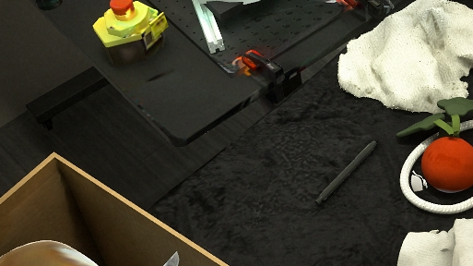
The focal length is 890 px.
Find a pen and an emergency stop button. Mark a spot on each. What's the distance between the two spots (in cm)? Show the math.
Pen: at (358, 159), depth ≈ 128.9 cm
Emergency stop button: at (126, 18), depth ≈ 153.5 cm
Difference across the image ≈ 44.2 cm
Depth difference = 153.5 − 128.9 = 24.6 cm
Distance = √(difference across the image² + depth difference²) = √(44.2² + 24.6²) = 50.6 cm
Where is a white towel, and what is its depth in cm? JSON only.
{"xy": [385, 64], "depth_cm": 136.8}
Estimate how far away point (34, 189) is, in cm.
94.4
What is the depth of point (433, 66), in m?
1.349
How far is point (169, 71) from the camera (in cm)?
155.1
